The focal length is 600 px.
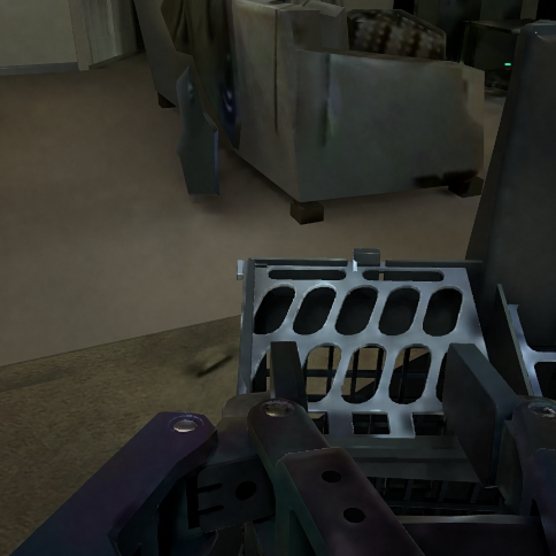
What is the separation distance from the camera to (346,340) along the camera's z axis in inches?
8.53

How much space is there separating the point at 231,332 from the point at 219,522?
1618 mm

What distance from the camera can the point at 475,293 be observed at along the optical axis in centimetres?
24.5

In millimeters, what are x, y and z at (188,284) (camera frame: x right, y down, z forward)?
(-288, 21, 1953)

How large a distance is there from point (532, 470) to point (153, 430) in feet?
0.222

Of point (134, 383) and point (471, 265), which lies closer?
point (471, 265)

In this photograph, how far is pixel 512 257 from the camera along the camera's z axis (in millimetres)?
232

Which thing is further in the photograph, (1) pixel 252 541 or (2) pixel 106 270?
(2) pixel 106 270

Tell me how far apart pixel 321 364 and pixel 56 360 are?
702 millimetres

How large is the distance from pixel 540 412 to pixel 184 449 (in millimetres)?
72

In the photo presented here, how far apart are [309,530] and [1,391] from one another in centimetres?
158.5

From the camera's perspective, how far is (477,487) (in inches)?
7.89

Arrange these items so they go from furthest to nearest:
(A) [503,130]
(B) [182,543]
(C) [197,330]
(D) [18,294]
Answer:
(D) [18,294], (C) [197,330], (A) [503,130], (B) [182,543]

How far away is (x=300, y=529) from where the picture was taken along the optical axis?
3.84 inches

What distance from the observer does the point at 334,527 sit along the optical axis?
0.082 meters

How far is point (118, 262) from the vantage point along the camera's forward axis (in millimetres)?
2066

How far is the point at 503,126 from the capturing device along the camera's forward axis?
22.2cm

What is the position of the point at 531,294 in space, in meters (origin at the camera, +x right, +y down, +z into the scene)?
(0.099, 0.007, 0.237)

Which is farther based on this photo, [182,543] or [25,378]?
[25,378]

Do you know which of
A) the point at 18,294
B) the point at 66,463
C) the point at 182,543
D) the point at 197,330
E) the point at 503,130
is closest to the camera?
the point at 182,543

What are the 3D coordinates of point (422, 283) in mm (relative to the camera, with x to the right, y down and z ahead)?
(56, 2, 234)

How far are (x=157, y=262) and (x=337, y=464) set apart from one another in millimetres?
2021

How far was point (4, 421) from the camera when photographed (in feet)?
4.601
